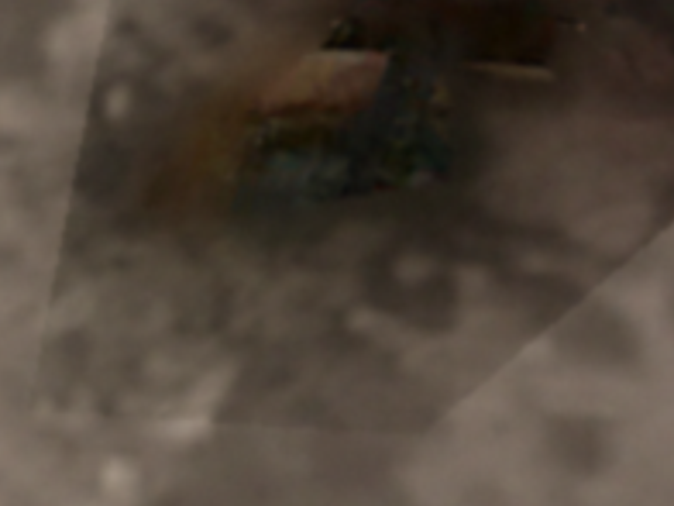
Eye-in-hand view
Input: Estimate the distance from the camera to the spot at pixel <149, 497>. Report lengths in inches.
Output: approximately 27.6in
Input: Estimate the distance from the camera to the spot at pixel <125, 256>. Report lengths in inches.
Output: approximately 29.6in
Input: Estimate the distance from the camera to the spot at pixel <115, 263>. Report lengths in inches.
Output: approximately 29.6in
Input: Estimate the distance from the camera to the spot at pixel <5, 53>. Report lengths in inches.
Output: approximately 32.1in
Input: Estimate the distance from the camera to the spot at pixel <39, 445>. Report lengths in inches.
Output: approximately 28.4in
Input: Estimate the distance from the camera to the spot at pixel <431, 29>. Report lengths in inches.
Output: approximately 30.1in
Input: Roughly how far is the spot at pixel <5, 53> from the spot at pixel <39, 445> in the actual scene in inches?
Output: approximately 8.7in
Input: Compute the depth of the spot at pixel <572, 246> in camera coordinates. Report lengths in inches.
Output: approximately 27.8in
